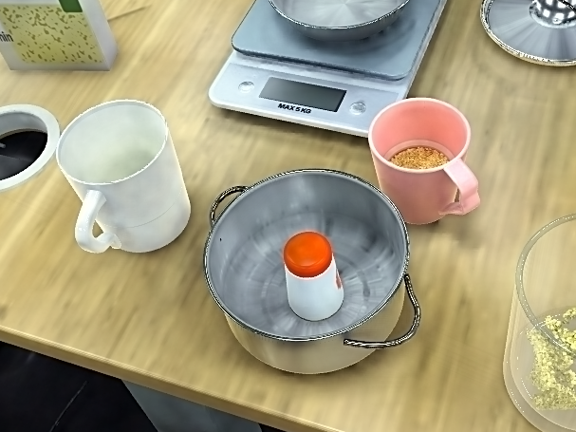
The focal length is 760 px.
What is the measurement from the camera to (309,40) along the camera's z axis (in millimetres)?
596

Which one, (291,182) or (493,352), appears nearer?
(493,352)

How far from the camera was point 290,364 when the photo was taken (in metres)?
0.439

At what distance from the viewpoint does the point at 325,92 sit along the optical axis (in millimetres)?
573

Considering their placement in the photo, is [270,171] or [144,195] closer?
[144,195]

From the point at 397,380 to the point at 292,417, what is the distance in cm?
6.5

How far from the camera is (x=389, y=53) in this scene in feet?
1.884

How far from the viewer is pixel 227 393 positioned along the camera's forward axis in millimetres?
455

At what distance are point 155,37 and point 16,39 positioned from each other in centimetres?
11.6

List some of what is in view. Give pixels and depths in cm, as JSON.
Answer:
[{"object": "pink mug", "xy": [398, 121], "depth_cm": 49.9}, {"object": "steel pot", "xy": [324, 206], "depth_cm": 50.2}, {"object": "carton box", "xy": [32, 1], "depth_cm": 59.6}, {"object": "white mug", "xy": [128, 140], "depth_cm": 52.7}]

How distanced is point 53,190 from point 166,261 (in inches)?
4.71

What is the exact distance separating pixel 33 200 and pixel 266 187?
0.199m

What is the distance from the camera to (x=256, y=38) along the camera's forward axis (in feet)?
1.986

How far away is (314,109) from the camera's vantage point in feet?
1.850

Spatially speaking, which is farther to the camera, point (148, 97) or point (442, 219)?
point (148, 97)

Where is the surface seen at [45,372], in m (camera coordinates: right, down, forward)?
(-0.426, 0.275, 1.333)

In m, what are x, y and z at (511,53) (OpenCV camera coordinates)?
(0.176, -0.128, 0.594)

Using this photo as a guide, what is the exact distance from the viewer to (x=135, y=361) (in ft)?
1.562
